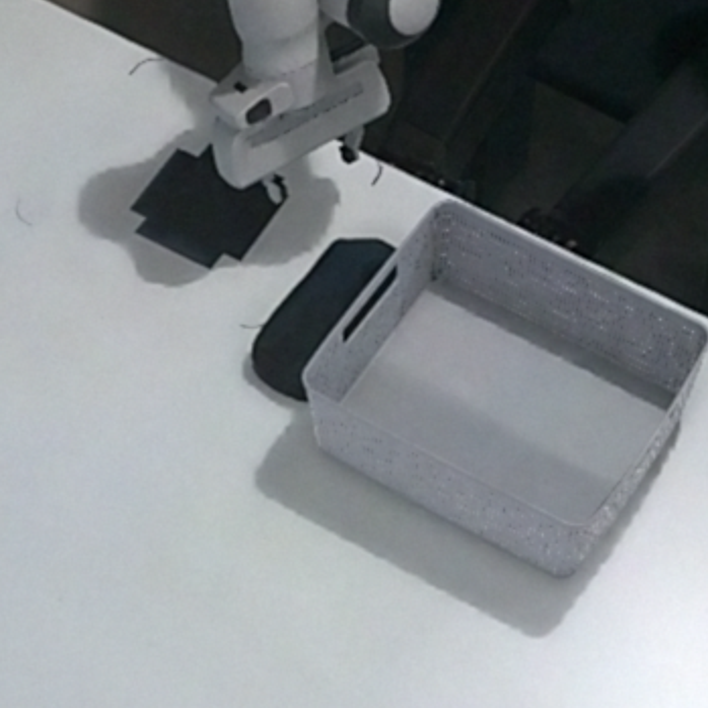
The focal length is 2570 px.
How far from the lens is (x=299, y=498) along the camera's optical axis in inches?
105.73

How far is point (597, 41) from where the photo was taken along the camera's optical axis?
343.2 centimetres

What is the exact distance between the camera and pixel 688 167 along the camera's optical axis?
10.625 feet

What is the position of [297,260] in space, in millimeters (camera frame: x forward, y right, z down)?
(2855, -63, -103)

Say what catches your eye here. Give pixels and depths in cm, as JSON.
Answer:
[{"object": "grey container", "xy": [579, 429], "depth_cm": 272.7}]

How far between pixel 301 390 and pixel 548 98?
134.3 cm

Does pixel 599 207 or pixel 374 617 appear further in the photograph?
pixel 599 207

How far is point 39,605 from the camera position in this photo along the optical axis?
2.612 m

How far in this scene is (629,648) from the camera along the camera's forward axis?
2592 millimetres

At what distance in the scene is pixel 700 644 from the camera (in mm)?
2595

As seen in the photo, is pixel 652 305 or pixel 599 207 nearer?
pixel 652 305

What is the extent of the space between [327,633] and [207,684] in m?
0.133

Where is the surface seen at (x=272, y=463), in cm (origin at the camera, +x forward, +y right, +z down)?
(270.9, -8.5, 11.5)

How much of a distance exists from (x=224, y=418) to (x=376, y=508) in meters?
0.195

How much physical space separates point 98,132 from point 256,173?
295 millimetres

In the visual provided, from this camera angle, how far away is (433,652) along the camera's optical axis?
2587mm

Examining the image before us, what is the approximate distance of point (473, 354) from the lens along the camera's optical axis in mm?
2779
